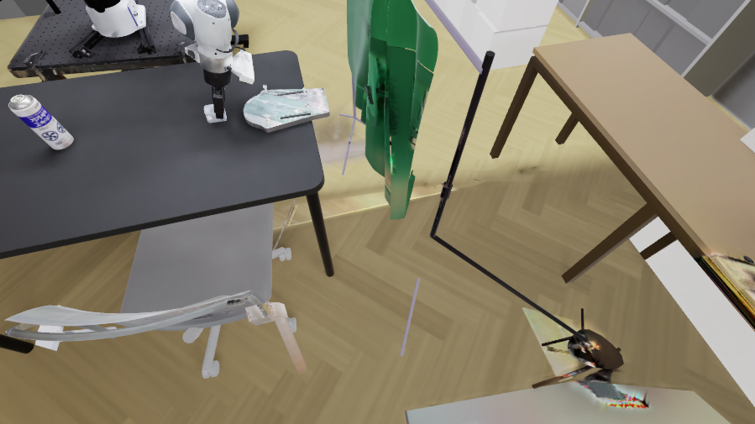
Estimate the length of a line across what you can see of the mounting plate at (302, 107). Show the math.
True size ~ 27.9 cm
Edge pixels: (243, 114), (324, 93)
Apparent size = sqrt((324 - 243)**2 + (114 - 93)**2) = 84 px
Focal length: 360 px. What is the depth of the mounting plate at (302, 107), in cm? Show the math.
Depth = focal length * true size / apparent size = 360 * 27.9 / 84 = 119.6 cm
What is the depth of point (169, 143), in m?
1.125
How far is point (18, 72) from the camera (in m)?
1.291
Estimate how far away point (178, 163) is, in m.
1.080
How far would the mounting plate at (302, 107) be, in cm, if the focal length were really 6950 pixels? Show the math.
Depth = focal length * true size / apparent size = 6950 * 27.9 / 84 = 2308.4 cm
